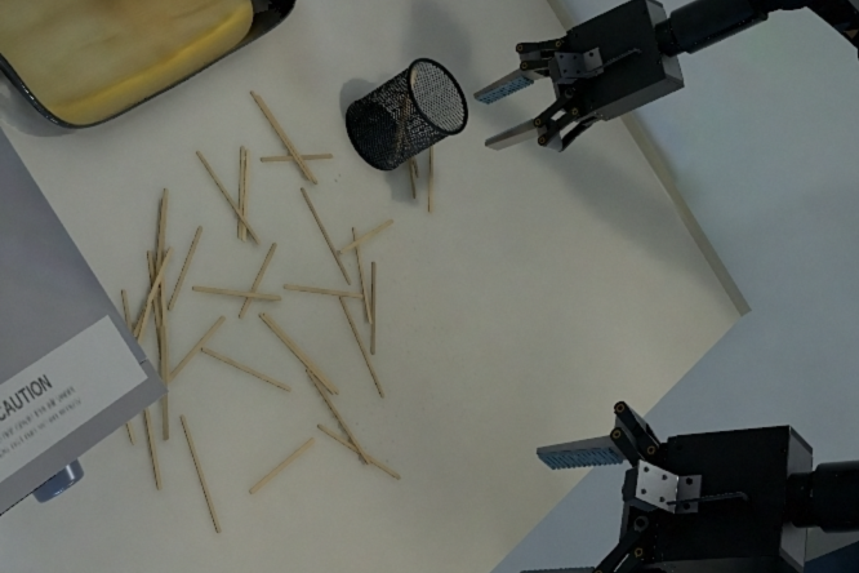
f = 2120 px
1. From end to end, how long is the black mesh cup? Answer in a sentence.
The length of the black mesh cup is about 0.13 m.
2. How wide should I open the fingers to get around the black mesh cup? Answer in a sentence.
The black mesh cup is approximately 0.08 m in width.
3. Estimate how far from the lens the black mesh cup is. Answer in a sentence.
In camera coordinates, the black mesh cup has a depth of 2.22 m.
